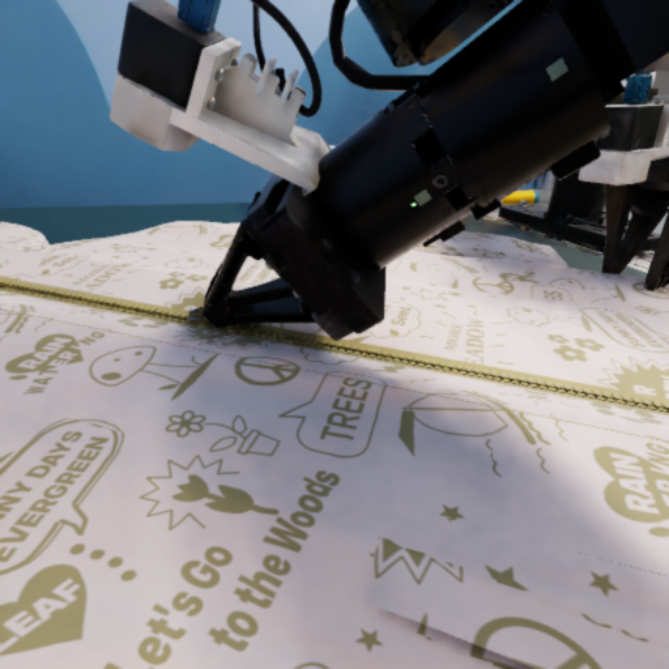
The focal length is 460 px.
> I want to know how far point (485,96) is from the camera. Give it in m. Leave out the unit.
0.162
> I'm trying to figure out how much farther back point (71,328) is than point (512,93). Any idea in m? Leave out the unit.
0.075
> Point (295,549) or point (528,163), which one's closer?
point (295,549)
> For the log: distance between point (38,410) and point (230,583) in m? Leave out the unit.
0.114
> what's the real distance point (71,328) to point (485,96)
Give it in m. Leave out the unit.
0.217
> What depth does the camera see point (38,410) at in m? Leave out the unit.
0.182
